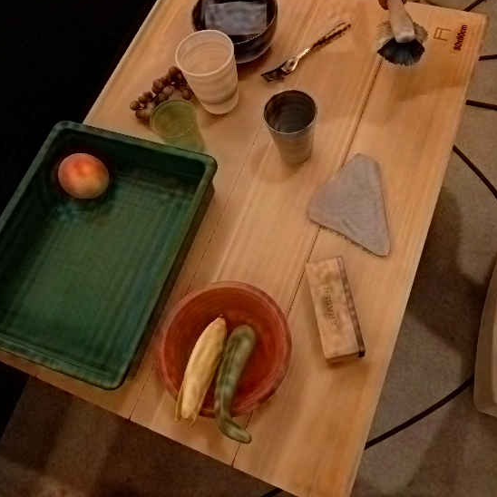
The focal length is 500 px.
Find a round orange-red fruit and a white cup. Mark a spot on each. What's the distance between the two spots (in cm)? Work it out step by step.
Round orange-red fruit: at (91, 182), depth ~ 72.6 cm
White cup: at (218, 85), depth ~ 74.1 cm
Difference across the image ~ 23.4 cm
Depth difference = 74.1 - 72.6 = 1.5 cm
Straight-line distance = sqrt(difference across the image**2 + depth difference**2) = sqrt(23.4**2 + 1.5**2) = 23.4 cm
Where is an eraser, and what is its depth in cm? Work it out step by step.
Location: (339, 325)
Opposite edges: (324, 259), (346, 359)
Size in pixels = sqrt((346 - 324)**2 + (359 - 259)**2) = 102 px
Physical size ~ 13.1 cm
Depth = focal length * physical size / size in pixels = 500 * 13.1 / 102 = 64.2 cm
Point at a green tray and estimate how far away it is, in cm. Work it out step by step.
Location: (81, 305)
Opposite edges: (32, 361), (129, 136)
Size in pixels = sqrt((129 - 32)**2 + (361 - 136)**2) = 245 px
Physical size ~ 33.1 cm
Depth = focal length * physical size / size in pixels = 500 * 33.1 / 245 = 67.6 cm
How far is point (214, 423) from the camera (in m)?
0.63
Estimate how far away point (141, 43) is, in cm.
90.3
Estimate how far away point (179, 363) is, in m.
0.63
